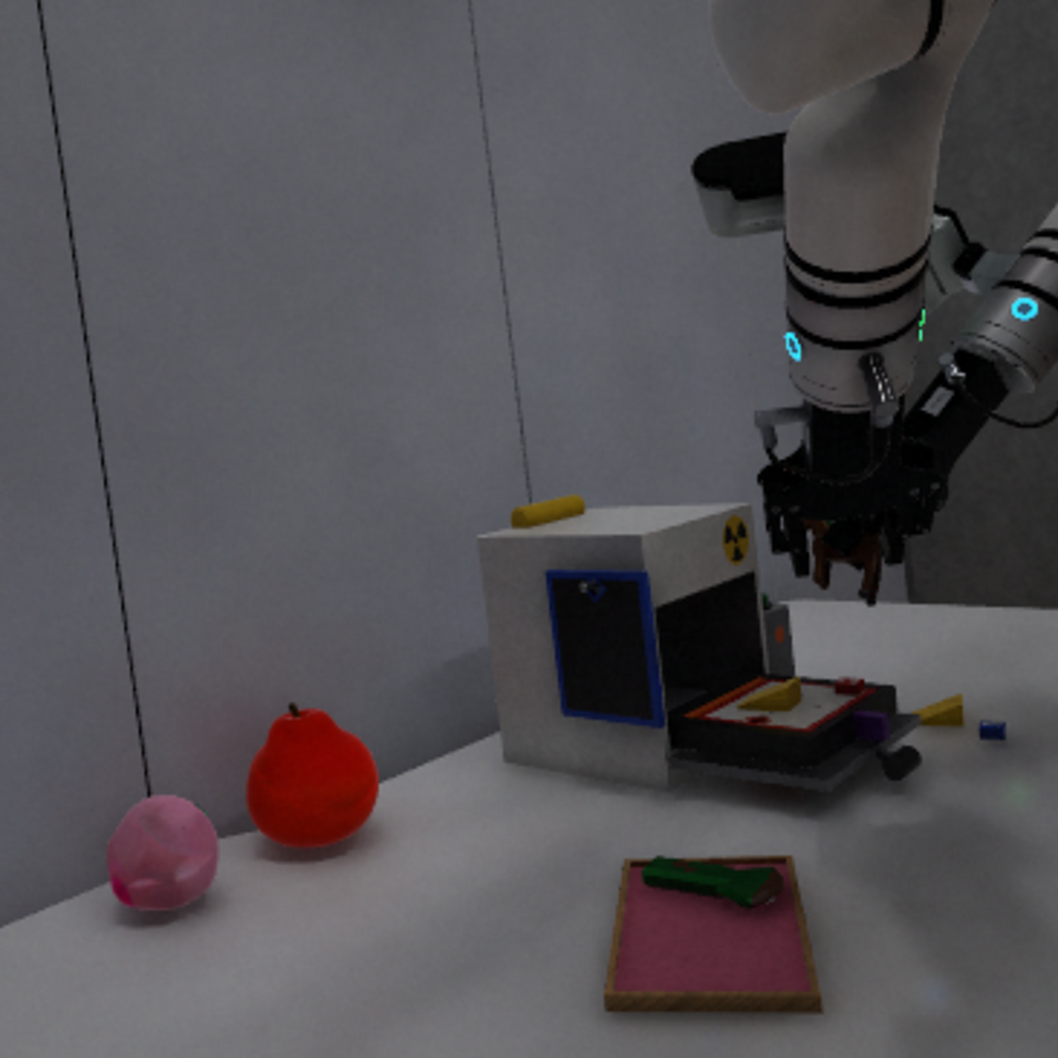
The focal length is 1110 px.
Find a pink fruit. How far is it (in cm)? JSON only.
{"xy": [154, 854], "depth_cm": 61.7}
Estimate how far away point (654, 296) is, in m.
1.15
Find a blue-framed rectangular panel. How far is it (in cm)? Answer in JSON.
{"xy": [622, 654], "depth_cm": 71.3}
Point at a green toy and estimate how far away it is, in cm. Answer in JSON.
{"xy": [770, 883], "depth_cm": 55.2}
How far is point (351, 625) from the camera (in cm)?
84.5
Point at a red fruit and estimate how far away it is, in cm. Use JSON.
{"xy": [313, 758], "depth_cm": 69.1}
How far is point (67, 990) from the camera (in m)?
0.56
